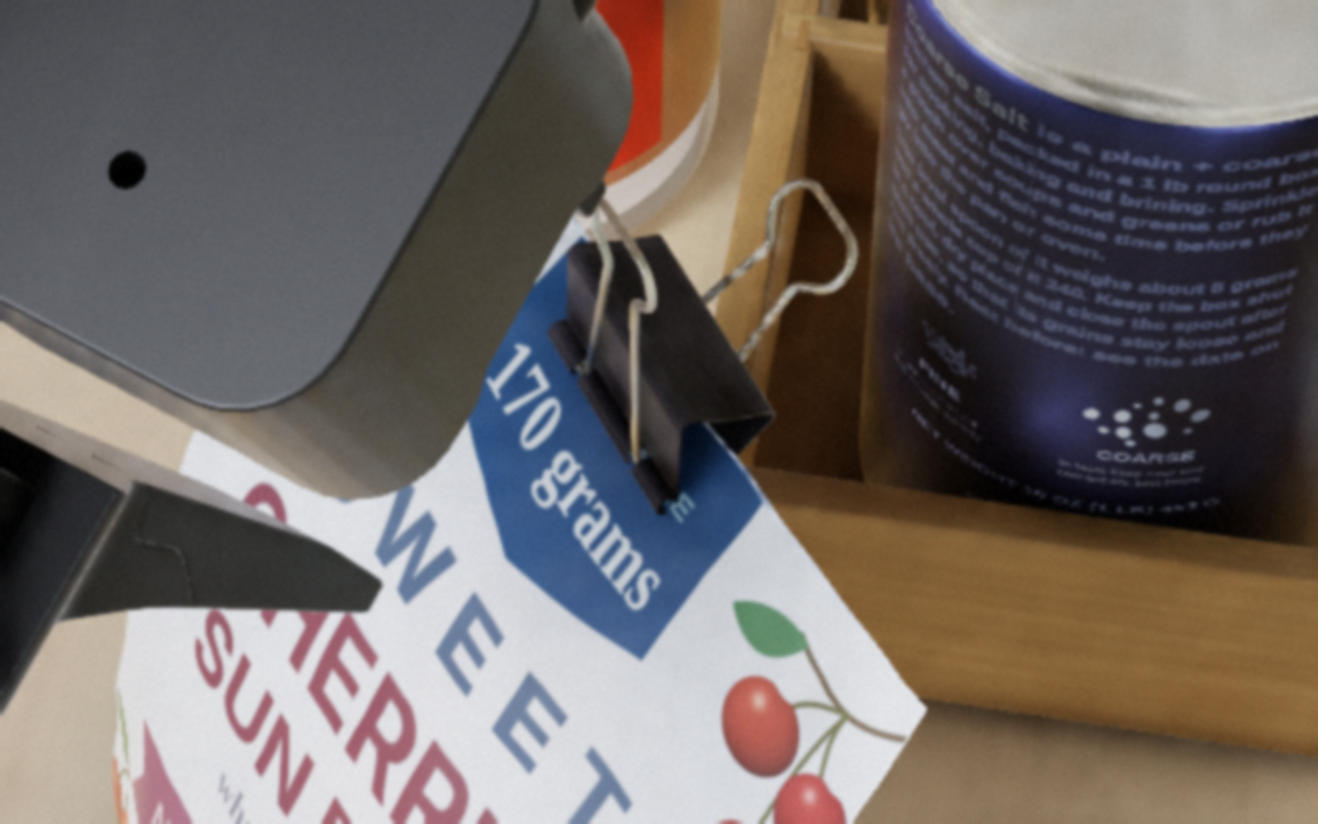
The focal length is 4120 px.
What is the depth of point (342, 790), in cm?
56.9
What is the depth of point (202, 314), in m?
0.322
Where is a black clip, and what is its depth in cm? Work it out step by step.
Position in the image: (633, 359)
Edge pixels: (581, 391), (841, 217)
Apparent size = sqrt((841 - 581)^2 + (391 - 217)^2) = 313 px
Real size ≈ 4.2 cm
Distance from the camera = focal length * real size / apparent size = 4120 * 4.2 / 313 = 55.3 cm
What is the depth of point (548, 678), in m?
0.536
